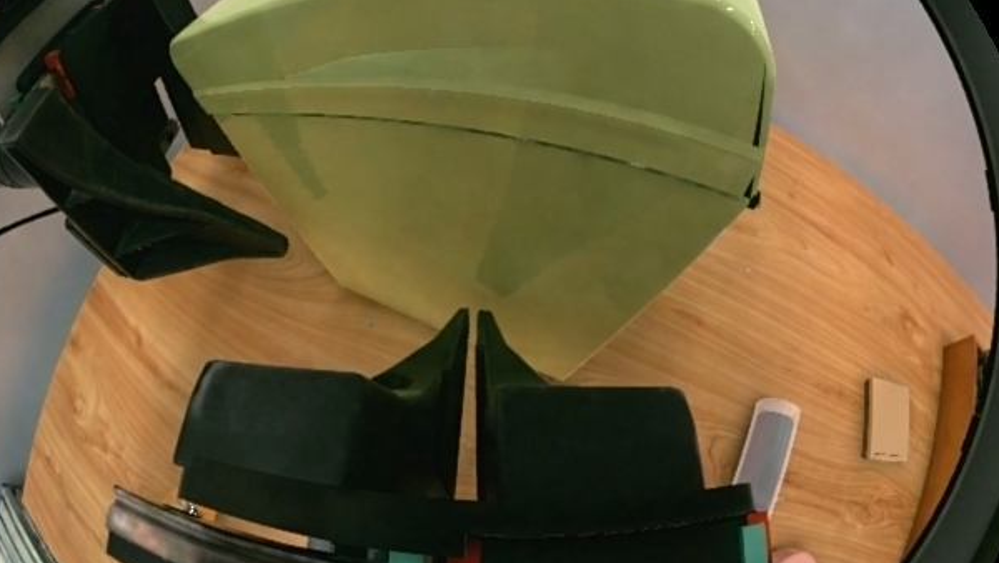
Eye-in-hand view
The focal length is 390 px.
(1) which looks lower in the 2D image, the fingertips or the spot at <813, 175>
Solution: the fingertips
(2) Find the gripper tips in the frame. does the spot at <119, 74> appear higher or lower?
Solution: higher
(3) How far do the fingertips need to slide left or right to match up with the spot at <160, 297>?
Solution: left: 9.9 inches
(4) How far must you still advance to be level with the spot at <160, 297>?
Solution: roughly 1.9 inches
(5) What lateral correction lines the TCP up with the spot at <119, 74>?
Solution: left: 5.4 inches
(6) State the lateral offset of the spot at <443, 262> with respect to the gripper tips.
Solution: left: 0.4 inches
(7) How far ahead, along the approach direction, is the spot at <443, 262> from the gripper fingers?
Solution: roughly 0.2 inches
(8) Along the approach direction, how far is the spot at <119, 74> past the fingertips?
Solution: roughly 1.3 inches
